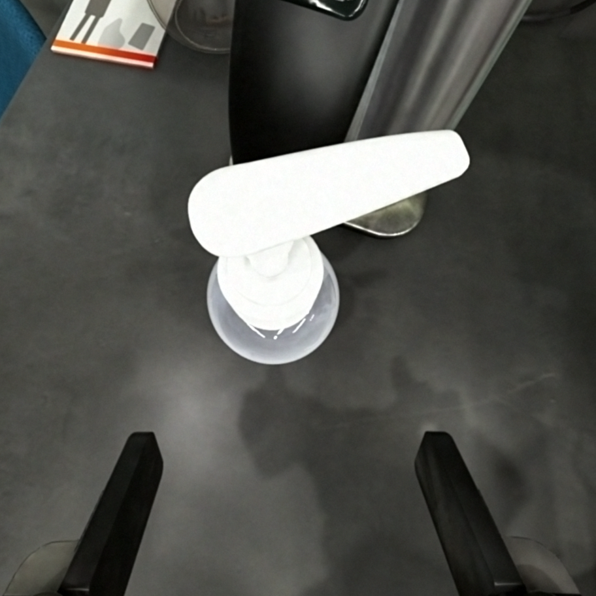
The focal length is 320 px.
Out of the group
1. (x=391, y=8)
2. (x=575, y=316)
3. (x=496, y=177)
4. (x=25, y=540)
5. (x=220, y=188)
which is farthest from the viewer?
(x=496, y=177)

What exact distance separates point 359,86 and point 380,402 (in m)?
0.216

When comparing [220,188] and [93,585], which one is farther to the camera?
[93,585]

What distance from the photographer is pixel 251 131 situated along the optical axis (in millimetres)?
92

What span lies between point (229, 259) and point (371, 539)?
239 millimetres

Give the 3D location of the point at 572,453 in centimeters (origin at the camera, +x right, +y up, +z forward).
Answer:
(19.3, -10.8, 24.8)

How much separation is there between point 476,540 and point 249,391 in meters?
0.181

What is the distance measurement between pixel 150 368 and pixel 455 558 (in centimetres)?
21.5

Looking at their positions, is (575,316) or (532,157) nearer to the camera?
(575,316)

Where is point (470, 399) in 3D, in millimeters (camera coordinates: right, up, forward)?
(125, -73, 251)

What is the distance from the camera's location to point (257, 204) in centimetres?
4.4

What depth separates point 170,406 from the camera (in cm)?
23.8

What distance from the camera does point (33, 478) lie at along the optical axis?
22.4 cm

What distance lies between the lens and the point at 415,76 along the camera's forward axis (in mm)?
142

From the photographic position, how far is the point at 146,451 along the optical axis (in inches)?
3.78

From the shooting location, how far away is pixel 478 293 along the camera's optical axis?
0.267m

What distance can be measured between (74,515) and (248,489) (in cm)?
11.9

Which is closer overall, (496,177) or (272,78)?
(272,78)

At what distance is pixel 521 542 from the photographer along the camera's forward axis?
3.28 inches

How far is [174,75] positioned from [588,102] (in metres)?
0.390

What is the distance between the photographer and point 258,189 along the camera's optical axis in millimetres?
45

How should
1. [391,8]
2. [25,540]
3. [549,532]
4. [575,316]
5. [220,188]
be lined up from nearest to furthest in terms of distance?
[220,188] → [391,8] → [25,540] → [549,532] → [575,316]

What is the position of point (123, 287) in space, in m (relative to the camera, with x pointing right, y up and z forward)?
(-0.141, 0.010, 0.252)
